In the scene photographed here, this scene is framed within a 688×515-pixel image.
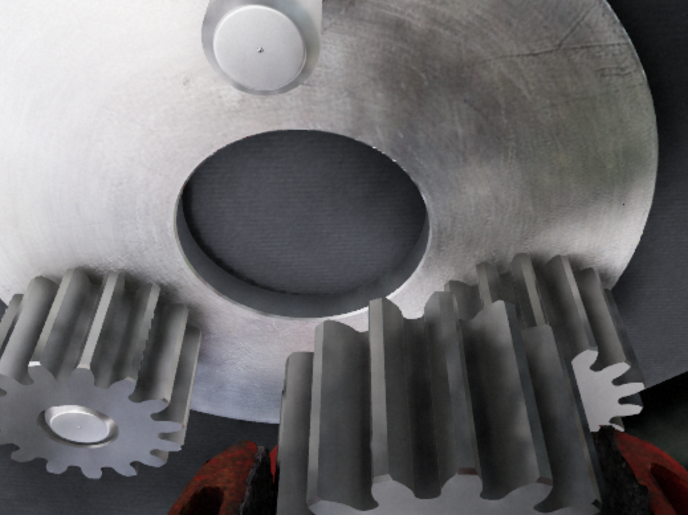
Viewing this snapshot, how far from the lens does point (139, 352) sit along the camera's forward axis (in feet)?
0.44

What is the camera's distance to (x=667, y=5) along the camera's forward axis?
0.12 meters

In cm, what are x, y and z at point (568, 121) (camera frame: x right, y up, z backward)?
(3.9, 2.4, -12.1)

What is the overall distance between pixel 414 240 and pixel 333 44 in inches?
2.09

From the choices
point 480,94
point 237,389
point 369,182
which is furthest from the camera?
point 237,389

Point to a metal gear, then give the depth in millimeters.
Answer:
(58, 336), 134 millimeters

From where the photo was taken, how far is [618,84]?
0.379ft

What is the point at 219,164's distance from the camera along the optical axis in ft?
0.45

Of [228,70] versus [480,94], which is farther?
[480,94]

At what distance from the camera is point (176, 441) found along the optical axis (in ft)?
0.48

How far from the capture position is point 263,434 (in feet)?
0.67

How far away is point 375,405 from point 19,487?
0.19 metres

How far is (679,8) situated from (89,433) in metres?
0.14

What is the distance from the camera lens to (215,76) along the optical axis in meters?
0.12

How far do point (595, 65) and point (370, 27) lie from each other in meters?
0.04

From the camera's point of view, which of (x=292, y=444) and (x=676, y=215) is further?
(x=676, y=215)

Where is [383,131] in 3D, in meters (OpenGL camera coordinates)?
(0.007, 0.022, -0.122)

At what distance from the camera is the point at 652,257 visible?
0.15 meters
